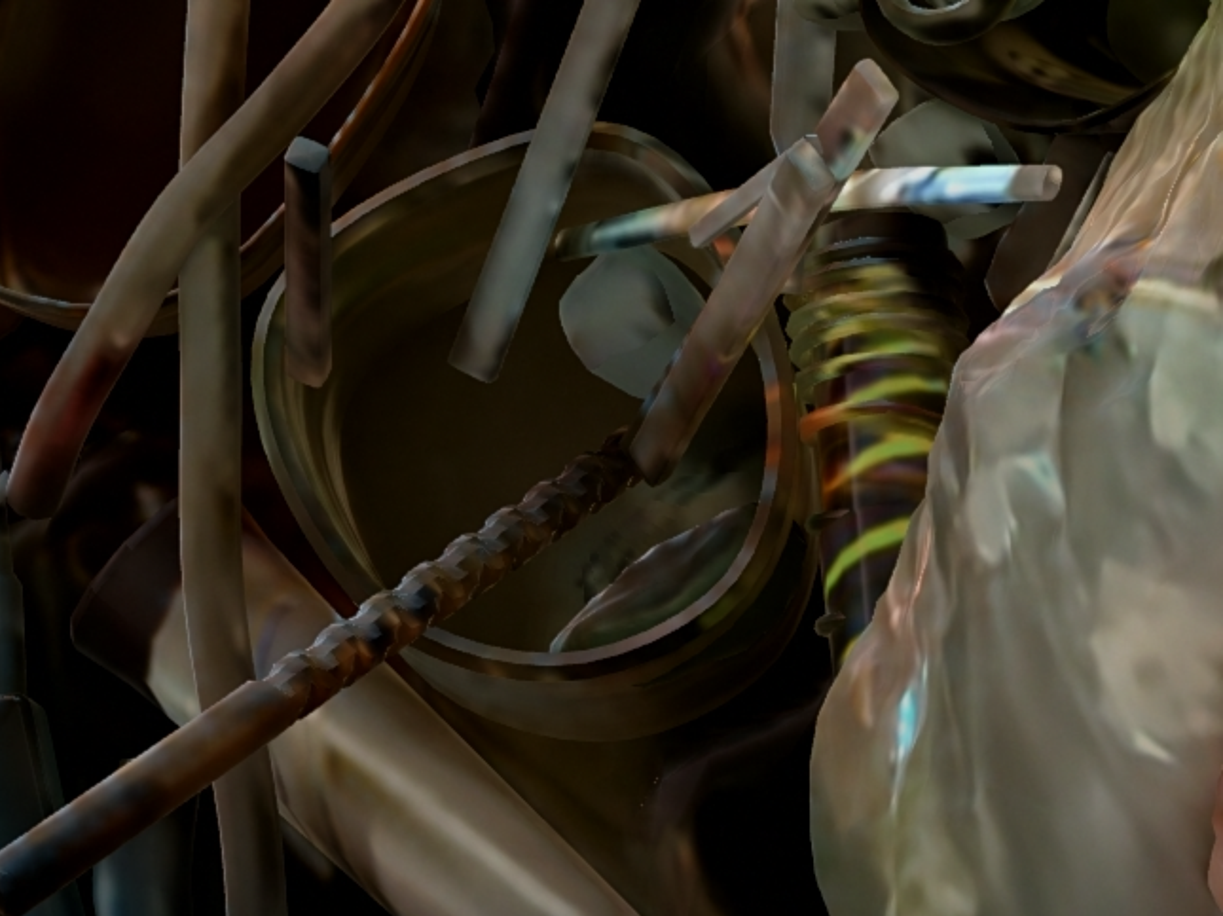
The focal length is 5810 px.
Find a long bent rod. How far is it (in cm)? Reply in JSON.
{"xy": [215, 632], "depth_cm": 157.7}
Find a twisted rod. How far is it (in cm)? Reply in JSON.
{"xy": [93, 816], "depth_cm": 135.1}
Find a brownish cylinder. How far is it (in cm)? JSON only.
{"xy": [404, 810], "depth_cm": 160.3}
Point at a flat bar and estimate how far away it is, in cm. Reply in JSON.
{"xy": [584, 65], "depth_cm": 150.2}
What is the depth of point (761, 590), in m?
1.521
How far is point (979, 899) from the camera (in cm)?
142.5
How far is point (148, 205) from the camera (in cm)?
164.8
